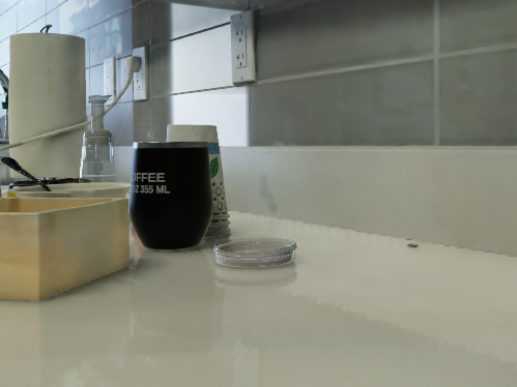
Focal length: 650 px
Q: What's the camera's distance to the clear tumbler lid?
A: approx. 592 millimetres
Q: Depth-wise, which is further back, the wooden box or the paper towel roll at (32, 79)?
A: the paper towel roll
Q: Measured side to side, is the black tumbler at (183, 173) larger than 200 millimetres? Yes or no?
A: no
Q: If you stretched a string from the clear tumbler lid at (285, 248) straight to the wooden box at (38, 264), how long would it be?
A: approx. 211 millimetres
